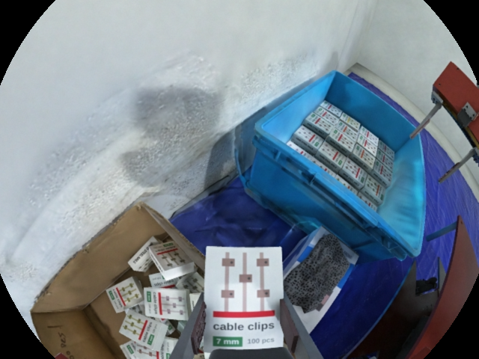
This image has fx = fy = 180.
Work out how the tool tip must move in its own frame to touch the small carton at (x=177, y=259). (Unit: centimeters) In the gripper's own frame, the offset from the fingertips to the small carton at (x=177, y=259) is 12.3 centimeters left, 3.6 centimeters down and 18.6 centimeters forward.
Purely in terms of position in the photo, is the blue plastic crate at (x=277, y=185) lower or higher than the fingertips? In the photo, the blue plastic crate at (x=277, y=185) appears higher than the fingertips.
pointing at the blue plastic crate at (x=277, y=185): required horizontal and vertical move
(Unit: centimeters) To line the gripper up with the blue plastic crate at (x=277, y=185), it should move 8.4 centimeters right and 11.1 centimeters up.
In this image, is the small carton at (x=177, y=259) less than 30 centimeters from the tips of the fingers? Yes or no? Yes
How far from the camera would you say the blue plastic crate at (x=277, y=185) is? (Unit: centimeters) The distance from the camera to the blue plastic crate at (x=277, y=185) is 40.1 centimeters.
